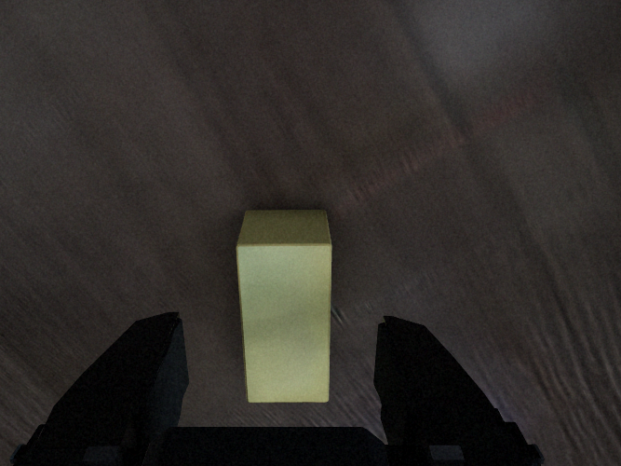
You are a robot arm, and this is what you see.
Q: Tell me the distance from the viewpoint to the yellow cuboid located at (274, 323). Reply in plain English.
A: 0.147 m.
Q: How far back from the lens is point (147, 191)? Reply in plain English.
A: It's about 0.158 m away.
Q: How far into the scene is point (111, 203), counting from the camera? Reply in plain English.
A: Roughly 0.160 m from the viewpoint.
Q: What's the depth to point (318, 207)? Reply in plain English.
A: About 0.162 m.
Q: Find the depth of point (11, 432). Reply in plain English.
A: Close to 0.203 m.
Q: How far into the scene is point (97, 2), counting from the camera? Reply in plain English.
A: Roughly 0.134 m.
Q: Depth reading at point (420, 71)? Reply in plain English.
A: 0.144 m from the camera.
